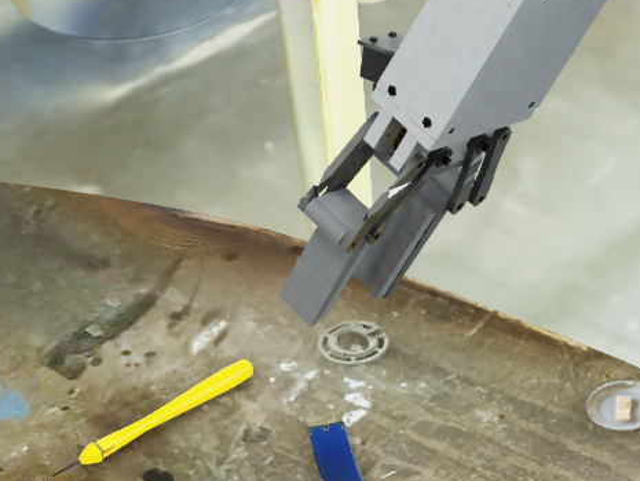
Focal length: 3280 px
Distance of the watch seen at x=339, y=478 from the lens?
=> Somewhere near 1.53 metres.
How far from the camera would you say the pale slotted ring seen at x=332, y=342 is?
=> Maybe 1.62 metres.
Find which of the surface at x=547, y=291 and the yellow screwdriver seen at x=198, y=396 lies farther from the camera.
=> I think the surface at x=547, y=291.
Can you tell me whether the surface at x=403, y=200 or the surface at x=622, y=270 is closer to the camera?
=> The closer one is the surface at x=403, y=200.
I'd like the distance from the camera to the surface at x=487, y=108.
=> Maybe 1.51 metres.
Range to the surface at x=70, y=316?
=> The camera is 1.66 metres from the surface at x=70, y=316.
